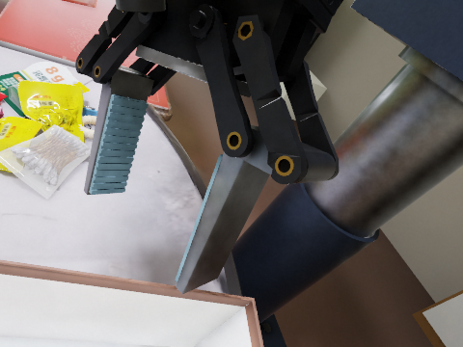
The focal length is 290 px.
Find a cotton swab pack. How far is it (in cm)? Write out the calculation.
Location: (43, 172)
Edges: (19, 178), (65, 130)
Apparent size = √((65 − 19)² + (178 − 130)²) = 66 px
True size ≈ 8.5 cm
Distance from the camera = focal length × true size ÷ apparent size = 290 × 8.5 ÷ 66 = 37.3 cm
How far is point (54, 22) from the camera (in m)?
0.799
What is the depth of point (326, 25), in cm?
11.1
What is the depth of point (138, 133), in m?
0.174
